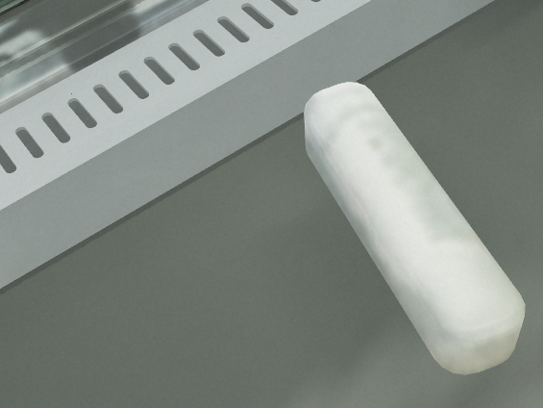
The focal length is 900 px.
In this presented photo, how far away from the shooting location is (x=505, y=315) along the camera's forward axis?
0.227 m

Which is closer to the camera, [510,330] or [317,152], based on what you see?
[510,330]

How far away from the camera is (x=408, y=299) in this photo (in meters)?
0.245

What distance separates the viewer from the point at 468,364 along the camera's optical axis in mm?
235

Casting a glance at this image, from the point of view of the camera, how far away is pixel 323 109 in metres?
0.275

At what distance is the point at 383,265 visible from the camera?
10.03 inches

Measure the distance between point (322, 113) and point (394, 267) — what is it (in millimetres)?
54

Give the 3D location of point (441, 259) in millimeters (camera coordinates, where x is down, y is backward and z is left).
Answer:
(14, -238, -43)

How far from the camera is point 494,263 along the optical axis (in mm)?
238

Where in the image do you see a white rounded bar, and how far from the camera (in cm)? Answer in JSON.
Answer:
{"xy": [430, 269], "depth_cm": 23.7}

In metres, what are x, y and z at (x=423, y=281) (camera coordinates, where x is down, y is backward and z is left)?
(0.020, -0.235, -0.038)

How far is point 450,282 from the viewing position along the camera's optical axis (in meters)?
0.234

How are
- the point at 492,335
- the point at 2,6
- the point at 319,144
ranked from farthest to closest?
1. the point at 2,6
2. the point at 319,144
3. the point at 492,335

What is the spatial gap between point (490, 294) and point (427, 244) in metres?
0.021

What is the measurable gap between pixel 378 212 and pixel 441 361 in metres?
0.042

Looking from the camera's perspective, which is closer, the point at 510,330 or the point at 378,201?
the point at 510,330

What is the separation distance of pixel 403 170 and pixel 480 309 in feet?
0.156

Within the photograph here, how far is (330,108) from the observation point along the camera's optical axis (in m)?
0.275
